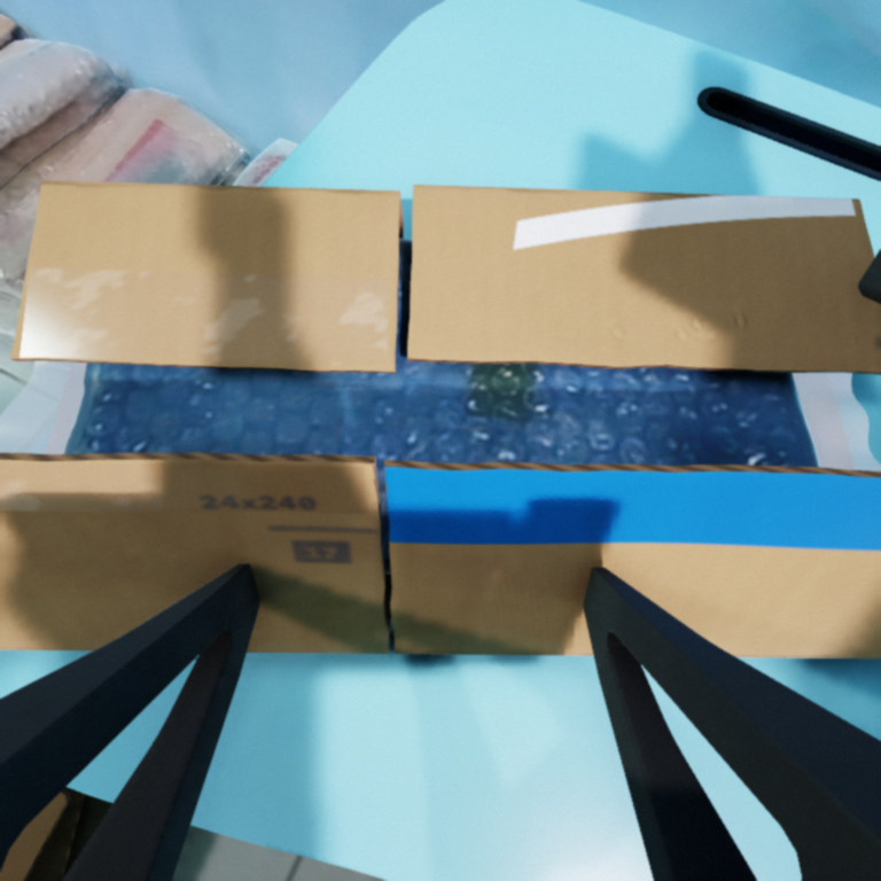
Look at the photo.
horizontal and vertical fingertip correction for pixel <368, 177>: left 1.1 inches, up 3.9 inches
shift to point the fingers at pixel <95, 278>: left 4.4 inches, up 2.6 inches
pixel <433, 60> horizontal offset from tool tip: right 0.1 inches
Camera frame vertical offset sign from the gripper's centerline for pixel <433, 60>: up
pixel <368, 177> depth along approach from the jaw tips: 5.8 inches
